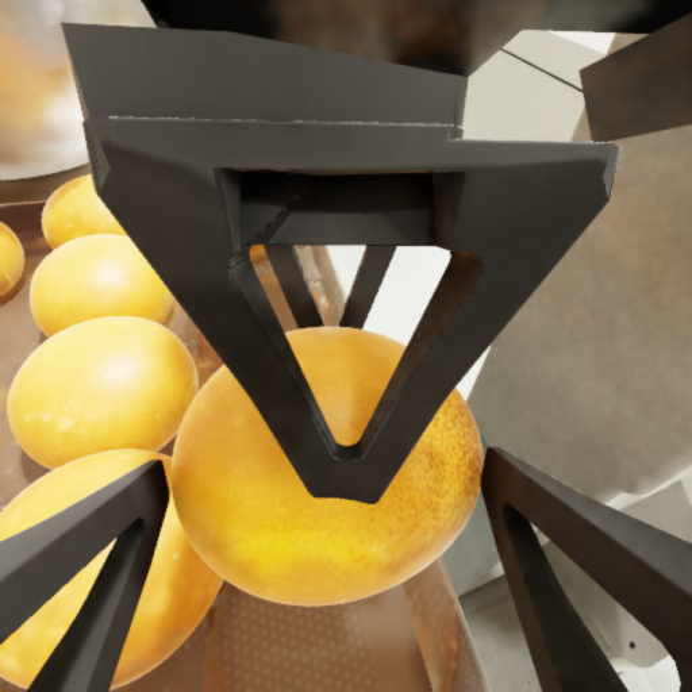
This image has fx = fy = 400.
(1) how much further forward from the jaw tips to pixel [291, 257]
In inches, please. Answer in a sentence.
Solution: Along the gripper's pointing direction, pixel [291, 257] lies ahead of the fingertips by 2.8in.
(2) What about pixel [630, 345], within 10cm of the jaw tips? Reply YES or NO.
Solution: NO
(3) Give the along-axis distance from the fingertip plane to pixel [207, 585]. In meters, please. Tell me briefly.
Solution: The axial distance from the jaws to pixel [207, 585] is 0.025m.
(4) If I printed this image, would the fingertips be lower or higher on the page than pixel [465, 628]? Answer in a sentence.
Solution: The fingertips are higher in the image.
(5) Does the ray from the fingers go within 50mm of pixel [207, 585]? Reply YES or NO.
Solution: NO
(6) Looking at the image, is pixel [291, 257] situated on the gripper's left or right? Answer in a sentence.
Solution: Compared with the jaws, pixel [291, 257] is off to the left.
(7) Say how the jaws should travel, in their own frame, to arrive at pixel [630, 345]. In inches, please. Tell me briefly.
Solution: Shift 7.6in to the right, 1.2in down and 5.5in forward.
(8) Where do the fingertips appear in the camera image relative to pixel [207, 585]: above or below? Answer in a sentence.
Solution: In the camera image, the fingertips are above pixel [207, 585].
